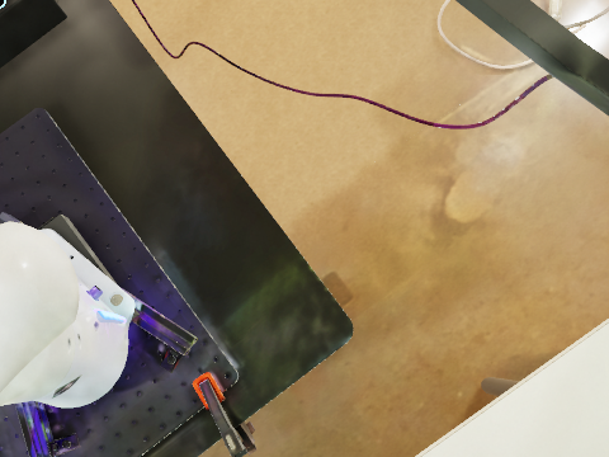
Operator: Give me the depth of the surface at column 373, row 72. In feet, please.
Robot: Around 6.2 feet
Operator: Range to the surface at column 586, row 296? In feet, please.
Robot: Around 5.8 feet
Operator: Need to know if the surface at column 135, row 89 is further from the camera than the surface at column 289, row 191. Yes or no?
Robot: No
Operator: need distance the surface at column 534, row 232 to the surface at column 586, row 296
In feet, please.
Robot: Around 0.6 feet
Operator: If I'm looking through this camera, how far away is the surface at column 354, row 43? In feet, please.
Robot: Around 6.3 feet
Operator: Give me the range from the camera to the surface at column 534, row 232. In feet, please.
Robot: Around 5.9 feet
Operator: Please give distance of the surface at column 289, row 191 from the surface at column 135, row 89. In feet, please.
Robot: Around 2.8 feet
